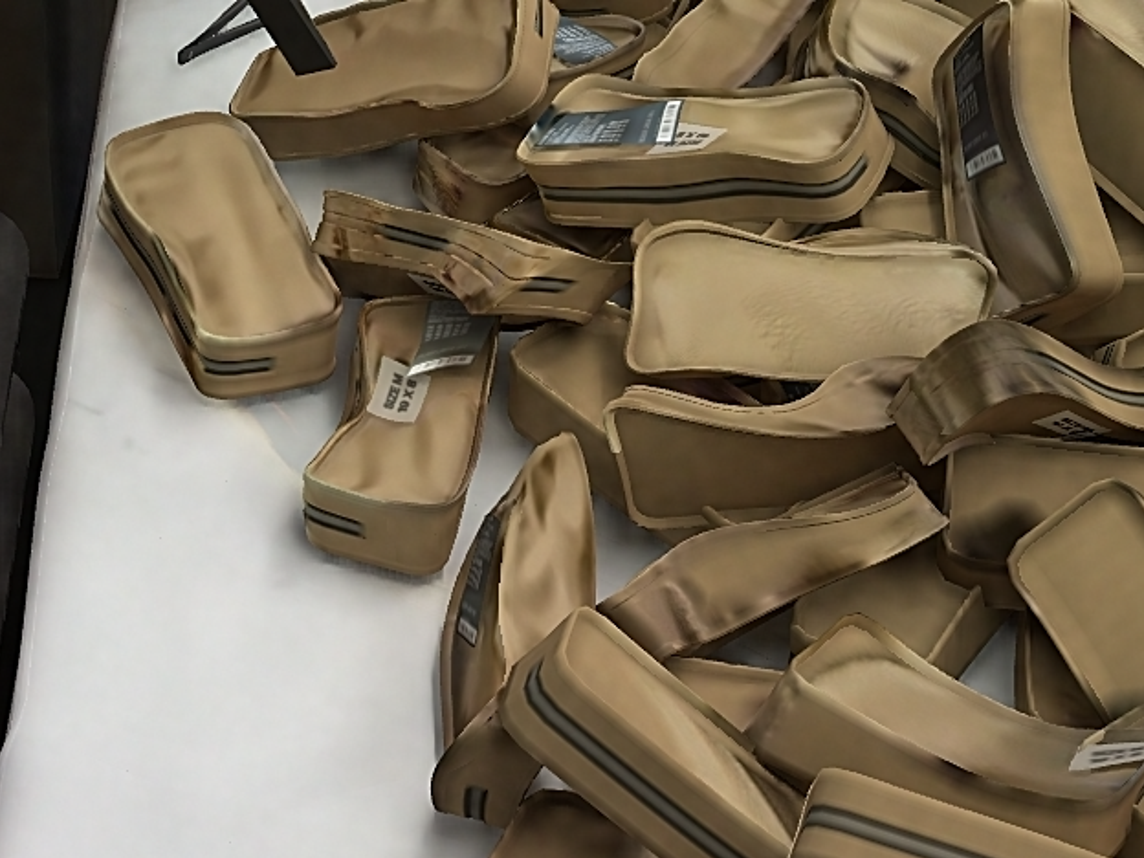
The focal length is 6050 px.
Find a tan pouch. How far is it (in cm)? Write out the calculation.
Pixel: (618, 142)
Edge pixels: (517, 149), (892, 155)
Span in pixels = √((892 − 517)² + (155 − 149)²) = 375 px
Actual span ≈ 20.3 cm
Depth = focal length × actual span ÷ span in pixels = 6050 × 20.3 ÷ 375 = 327.5 cm
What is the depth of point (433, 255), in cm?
320.3
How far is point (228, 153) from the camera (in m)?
3.34
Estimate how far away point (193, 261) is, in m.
3.28
